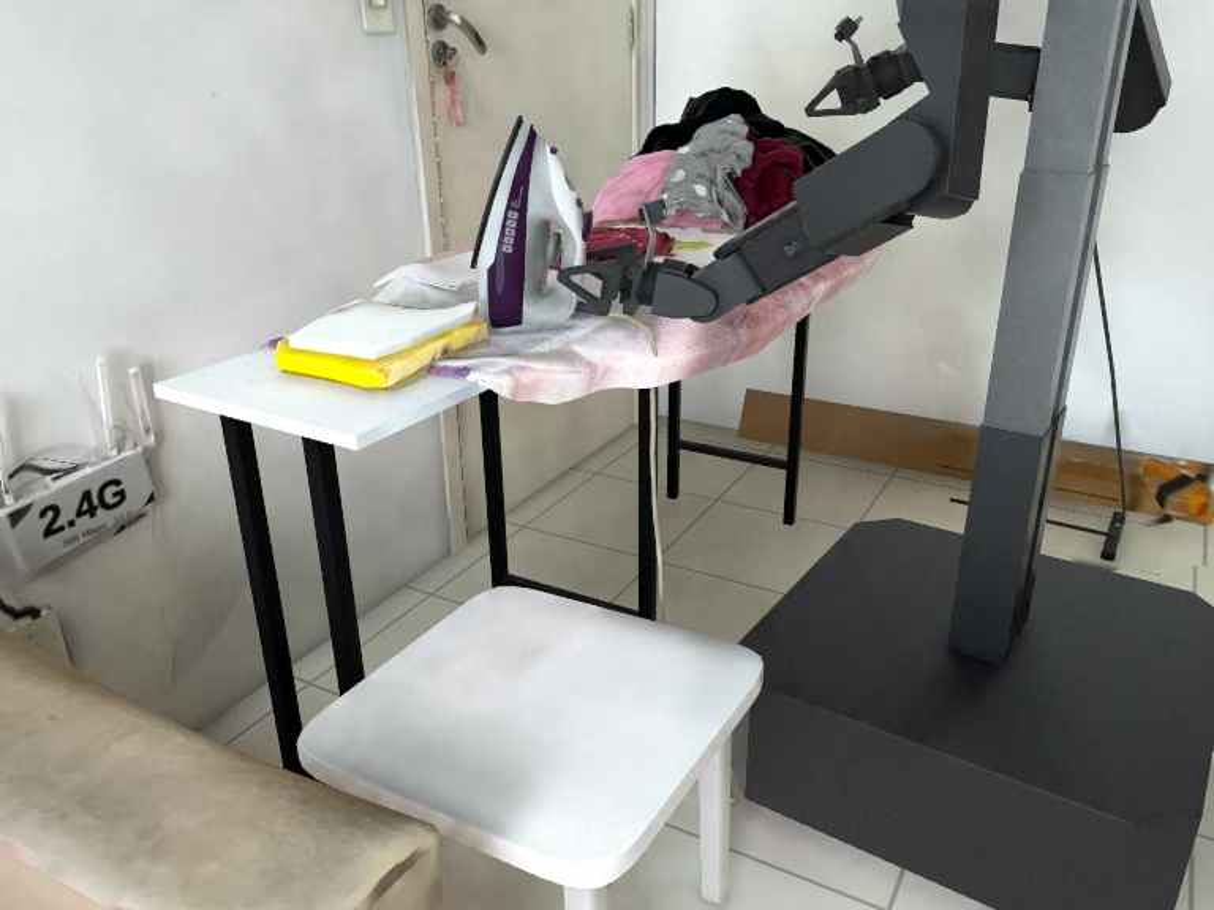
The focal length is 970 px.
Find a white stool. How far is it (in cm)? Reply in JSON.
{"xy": [584, 746], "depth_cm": 103.9}
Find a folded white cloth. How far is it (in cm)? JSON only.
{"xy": [384, 321], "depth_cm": 113.4}
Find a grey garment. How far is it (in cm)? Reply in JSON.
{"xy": [689, 171], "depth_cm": 179.0}
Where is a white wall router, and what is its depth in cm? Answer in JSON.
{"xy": [68, 517], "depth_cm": 135.7}
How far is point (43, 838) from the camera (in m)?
0.726
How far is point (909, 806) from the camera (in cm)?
127.2
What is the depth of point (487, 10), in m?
1.987
